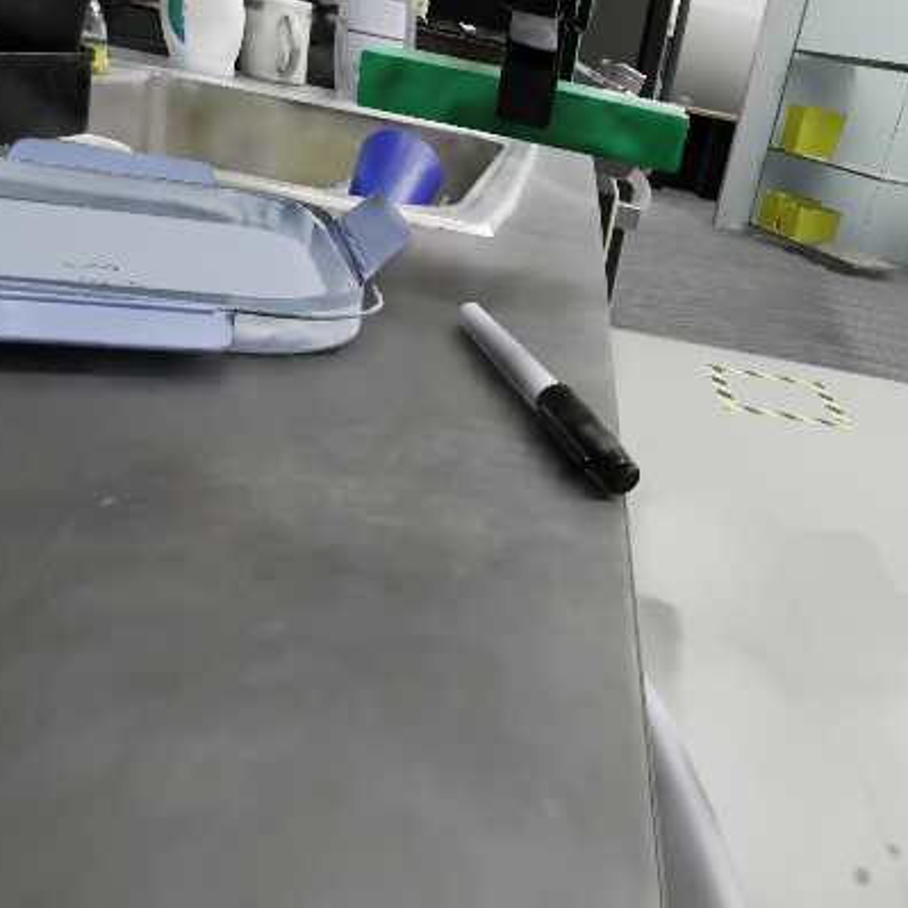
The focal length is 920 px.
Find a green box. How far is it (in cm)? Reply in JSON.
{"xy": [458, 80], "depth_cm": 35.0}
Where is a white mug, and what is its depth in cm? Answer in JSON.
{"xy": [283, 46], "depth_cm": 105.0}
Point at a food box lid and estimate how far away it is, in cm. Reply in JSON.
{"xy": [260, 285], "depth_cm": 32.8}
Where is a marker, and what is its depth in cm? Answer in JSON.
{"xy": [494, 342], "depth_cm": 29.8}
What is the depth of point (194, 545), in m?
0.177
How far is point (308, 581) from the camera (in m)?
0.173
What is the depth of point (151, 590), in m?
0.162
